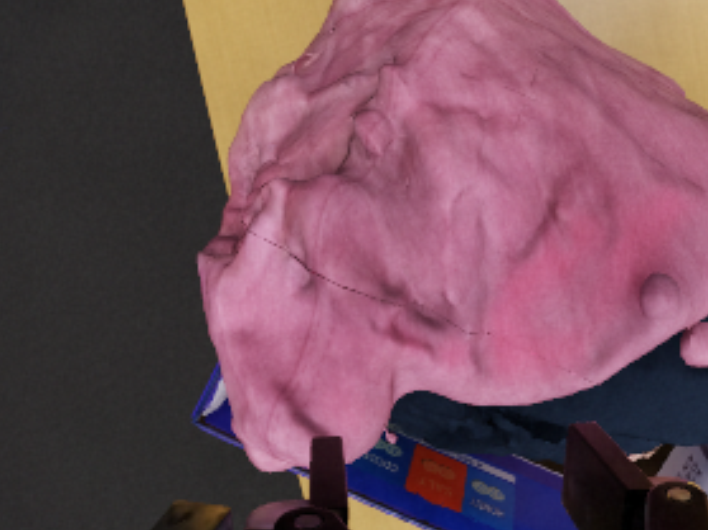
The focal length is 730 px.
- Give the range difference of point (706, 97) relative to point (452, 26). Roughly is fine.
- 0.22 meters
- Compute the depth of the pink cloth at (440, 115) in camera coordinates. Roughly is fine.
- 0.22 meters
- Give the 3D distance separating point (579, 234) and the pink cloth at (440, 115). Roughly is fine.
- 0.06 meters
- Can you tell how far point (227, 135) is from the camera? Roughly is fine.
- 0.55 meters
- what is distance of point (102, 341) to the camera
Roughly is fine.
- 1.49 meters
